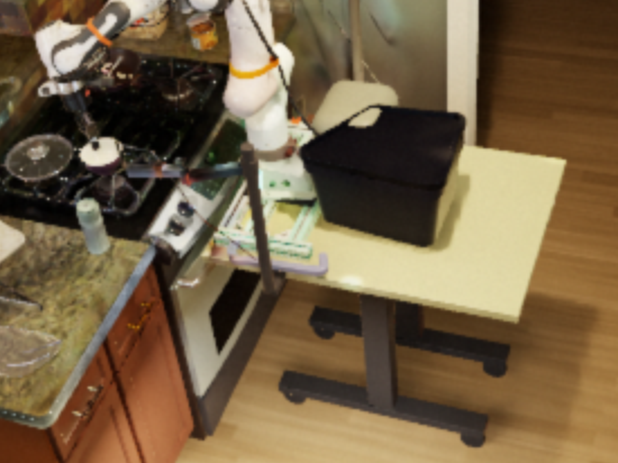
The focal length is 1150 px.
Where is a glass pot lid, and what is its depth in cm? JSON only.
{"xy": [30, 160], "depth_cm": 319.7}
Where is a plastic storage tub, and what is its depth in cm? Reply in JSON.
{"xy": [389, 207], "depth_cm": 297.1}
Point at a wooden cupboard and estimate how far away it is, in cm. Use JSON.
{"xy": [142, 367], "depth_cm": 314.6}
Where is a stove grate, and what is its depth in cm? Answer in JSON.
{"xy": [203, 66], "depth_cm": 349.4}
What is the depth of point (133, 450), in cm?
318.6
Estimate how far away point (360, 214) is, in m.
3.048
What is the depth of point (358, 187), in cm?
297.0
